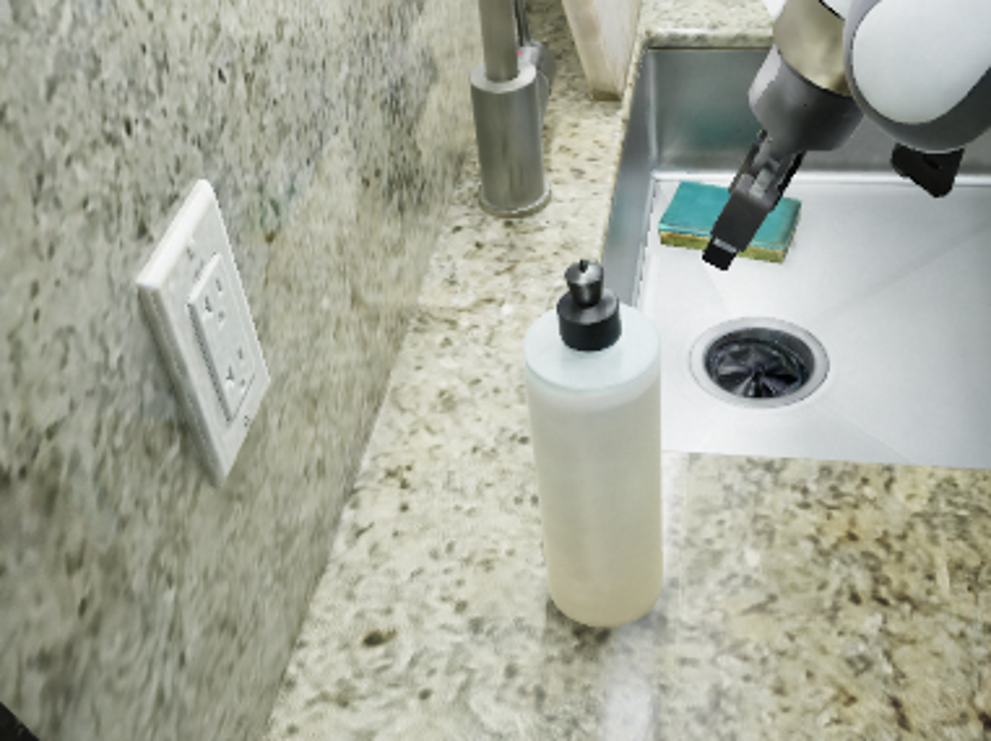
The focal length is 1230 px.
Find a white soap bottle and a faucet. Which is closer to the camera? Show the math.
White soap bottle: at (583, 406), depth ~ 53.2 cm
Faucet: at (498, 29), depth ~ 83.5 cm
Depths: 53.2 < 83.5
Closer: white soap bottle
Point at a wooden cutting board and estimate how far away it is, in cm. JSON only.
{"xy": [612, 40], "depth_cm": 102.2}
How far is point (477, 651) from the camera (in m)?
0.639
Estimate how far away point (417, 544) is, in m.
0.696
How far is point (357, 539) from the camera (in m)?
0.702
